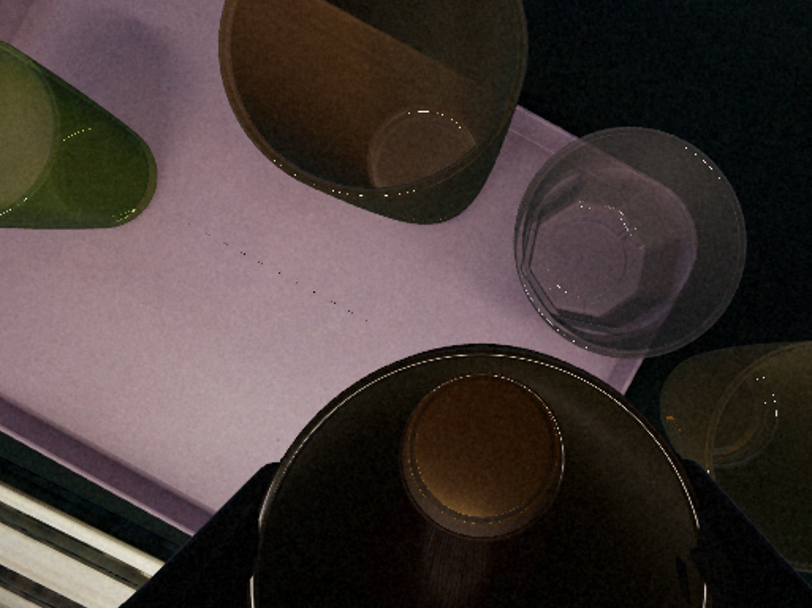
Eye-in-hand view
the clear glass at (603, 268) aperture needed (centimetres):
8.3
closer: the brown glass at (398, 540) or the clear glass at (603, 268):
brown glass
